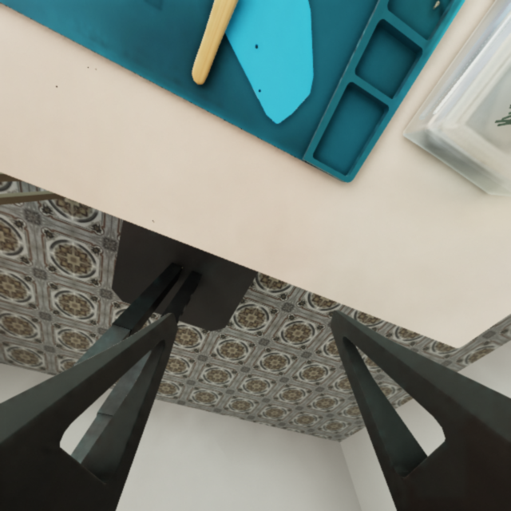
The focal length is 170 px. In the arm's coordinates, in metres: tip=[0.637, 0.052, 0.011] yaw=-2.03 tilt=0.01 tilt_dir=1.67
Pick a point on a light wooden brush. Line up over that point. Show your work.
Light wooden brush: pixel (213, 38)
Spot straight below the gripper: (254, 256)
Gap right in the picture ≈ -0.024 m
Gap up in the picture ≈ 0.166 m
Picture right, in the arm's axes = (cos(yaw), sin(yaw)) = (cos(-2.03), sin(-2.03)) = (-0.443, -0.896)
Picture up, in the arm's axes = (-sin(yaw), cos(yaw)) = (0.896, -0.443)
Move = gap right * picture right + gap up * picture up = -0.024 * (-0.443, -0.896) + 0.166 * (0.896, -0.443) = (0.159, -0.052) m
New position = tip + move = (0.637, 0.052) + (0.159, -0.052) = (0.796, 0.000) m
Length of the move = sqrt(0.159^2 + (-0.052)^2) = 0.167 m
Lined up to begin with (within 0.02 m)? 0.167 >= 0.02, so no
